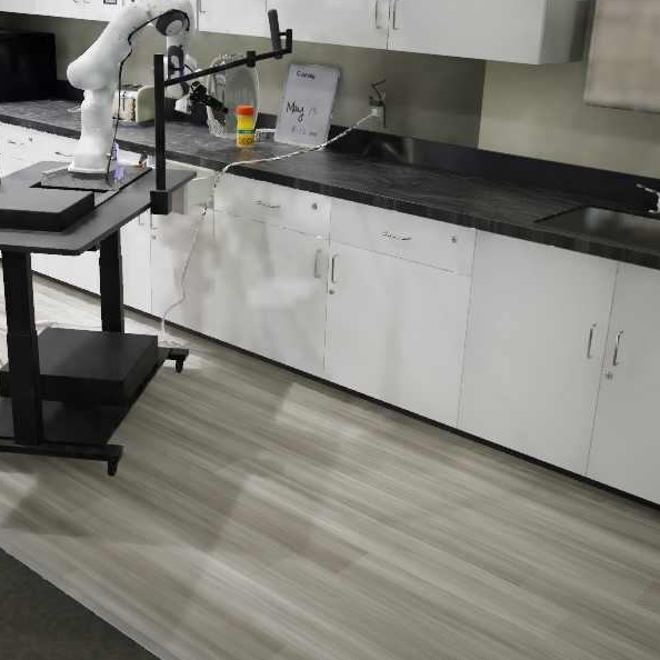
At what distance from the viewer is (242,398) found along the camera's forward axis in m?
3.65

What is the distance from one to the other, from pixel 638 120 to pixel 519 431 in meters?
1.14

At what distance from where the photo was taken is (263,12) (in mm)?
3800

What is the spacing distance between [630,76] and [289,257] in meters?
1.37

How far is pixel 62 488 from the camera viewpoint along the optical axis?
2.96 meters

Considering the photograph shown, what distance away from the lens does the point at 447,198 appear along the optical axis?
328.7 cm

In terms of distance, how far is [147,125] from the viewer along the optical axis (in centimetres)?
454.1

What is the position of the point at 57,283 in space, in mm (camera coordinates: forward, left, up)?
(4858, 1383, 234)

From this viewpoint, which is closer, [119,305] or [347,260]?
[347,260]

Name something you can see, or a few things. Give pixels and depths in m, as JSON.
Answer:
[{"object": "door", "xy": [280, 278], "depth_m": 3.699}, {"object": "small whiteboard", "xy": [317, 88], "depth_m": 4.090}, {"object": "drawer", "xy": [307, 215], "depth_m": 3.532}, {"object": "yellow bottle", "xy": [247, 133], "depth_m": 4.013}]

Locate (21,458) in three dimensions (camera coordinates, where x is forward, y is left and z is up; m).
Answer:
(3.127, 1.006, -0.419)

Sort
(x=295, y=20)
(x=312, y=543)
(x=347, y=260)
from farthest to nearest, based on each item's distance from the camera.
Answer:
1. (x=295, y=20)
2. (x=347, y=260)
3. (x=312, y=543)

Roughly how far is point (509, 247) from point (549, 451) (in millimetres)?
675

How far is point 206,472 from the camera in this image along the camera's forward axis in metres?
3.09

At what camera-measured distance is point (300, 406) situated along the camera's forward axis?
3603 millimetres

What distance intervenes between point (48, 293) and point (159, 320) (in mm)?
693

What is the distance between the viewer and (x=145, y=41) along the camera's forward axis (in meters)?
4.77

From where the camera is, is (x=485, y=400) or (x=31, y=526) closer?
(x=31, y=526)
